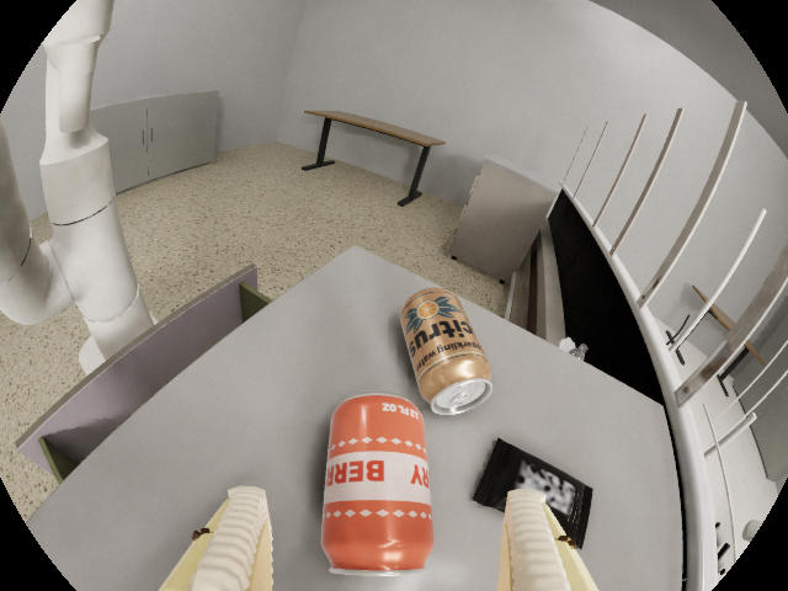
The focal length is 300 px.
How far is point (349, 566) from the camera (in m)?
0.104
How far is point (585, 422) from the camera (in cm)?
27.9
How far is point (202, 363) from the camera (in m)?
0.222
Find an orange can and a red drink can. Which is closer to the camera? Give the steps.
Orange can: pixel (442, 371), depth ≈ 22.5 cm
Red drink can: pixel (371, 532), depth ≈ 11.3 cm
Compare the depths: 11.3 < 22.5
Closer: red drink can
